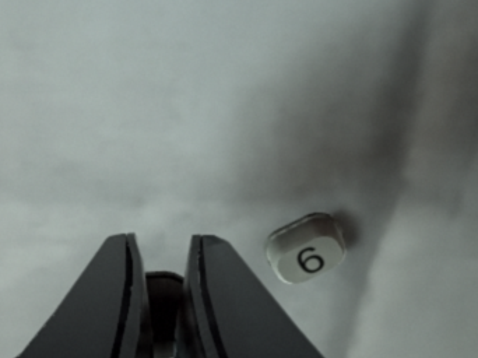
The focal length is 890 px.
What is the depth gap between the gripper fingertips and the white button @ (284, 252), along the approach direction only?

Depth-wise, along the approach, the white button @ (284, 252) lies in front of the fingers by 2 centimetres.

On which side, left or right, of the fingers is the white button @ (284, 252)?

The white button @ (284, 252) lies to the gripper's right.

